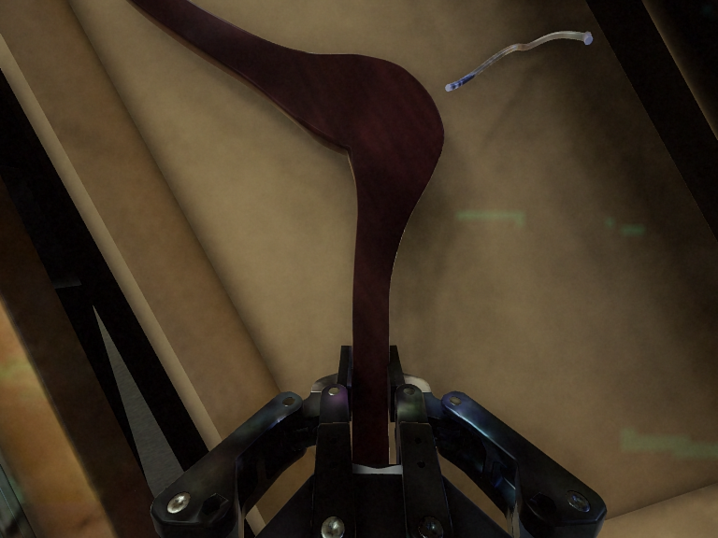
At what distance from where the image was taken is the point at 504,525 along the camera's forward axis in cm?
20.7

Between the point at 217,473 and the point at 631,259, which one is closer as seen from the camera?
the point at 217,473

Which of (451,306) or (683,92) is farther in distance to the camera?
(451,306)

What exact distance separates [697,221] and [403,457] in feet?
0.72

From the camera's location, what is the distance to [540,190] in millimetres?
188

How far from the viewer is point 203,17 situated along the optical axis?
0.570ft

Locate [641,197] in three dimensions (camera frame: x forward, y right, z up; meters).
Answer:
(0.180, 0.168, 0.042)

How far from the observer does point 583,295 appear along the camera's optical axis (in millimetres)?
189

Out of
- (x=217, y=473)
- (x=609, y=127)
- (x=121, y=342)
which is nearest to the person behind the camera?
(x=217, y=473)

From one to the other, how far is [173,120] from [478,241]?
23.0 centimetres

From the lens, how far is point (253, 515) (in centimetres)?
15.7

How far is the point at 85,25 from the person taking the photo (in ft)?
0.73

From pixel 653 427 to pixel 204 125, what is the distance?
356 millimetres

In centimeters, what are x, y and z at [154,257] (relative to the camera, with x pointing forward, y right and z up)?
(17.6, -11.9, 0.7)

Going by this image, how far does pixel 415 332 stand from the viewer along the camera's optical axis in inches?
8.08

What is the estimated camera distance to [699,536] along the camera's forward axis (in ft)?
0.55

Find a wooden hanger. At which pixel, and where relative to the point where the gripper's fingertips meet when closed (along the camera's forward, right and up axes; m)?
(395, 120), offset (-0.021, 0.013, 0.131)

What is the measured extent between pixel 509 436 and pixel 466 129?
170 millimetres
